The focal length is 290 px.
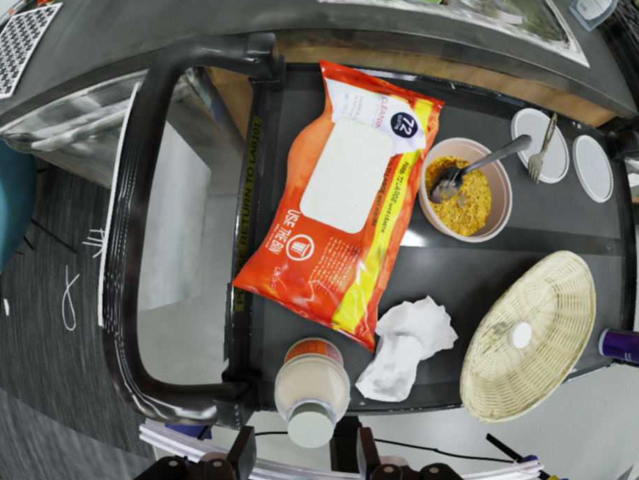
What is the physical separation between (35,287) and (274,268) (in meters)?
1.870

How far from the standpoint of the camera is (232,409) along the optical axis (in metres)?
0.221

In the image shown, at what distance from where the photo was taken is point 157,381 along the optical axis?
0.686ft

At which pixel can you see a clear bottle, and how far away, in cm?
(305,379), 18.8 cm

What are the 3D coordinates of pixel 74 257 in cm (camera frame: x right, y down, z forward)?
(-128.5, 9.5, 111.3)

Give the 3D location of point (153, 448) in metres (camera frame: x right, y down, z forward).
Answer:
(-0.835, 1.052, 1.005)

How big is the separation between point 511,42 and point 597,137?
0.247 meters

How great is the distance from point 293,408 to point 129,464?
68.32 inches

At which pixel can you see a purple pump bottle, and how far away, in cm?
[608,342], 26.5 cm

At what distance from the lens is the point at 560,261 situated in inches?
10.40

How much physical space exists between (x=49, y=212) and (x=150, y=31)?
157.1 cm

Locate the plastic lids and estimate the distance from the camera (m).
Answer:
[586,155], 0.320 m

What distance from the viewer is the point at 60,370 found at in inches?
40.86

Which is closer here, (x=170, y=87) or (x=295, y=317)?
(x=170, y=87)

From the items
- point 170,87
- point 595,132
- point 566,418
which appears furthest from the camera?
point 566,418

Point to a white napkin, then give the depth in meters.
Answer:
(425, 321), 0.281 meters

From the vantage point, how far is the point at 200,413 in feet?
0.695

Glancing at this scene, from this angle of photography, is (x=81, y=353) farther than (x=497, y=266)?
Yes

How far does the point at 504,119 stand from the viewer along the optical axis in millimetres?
327

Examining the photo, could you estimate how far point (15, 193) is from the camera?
24.42 inches

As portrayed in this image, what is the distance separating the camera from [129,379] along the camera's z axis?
18.3cm

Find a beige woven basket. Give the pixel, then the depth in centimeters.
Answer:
[491,365], 28.6 centimeters
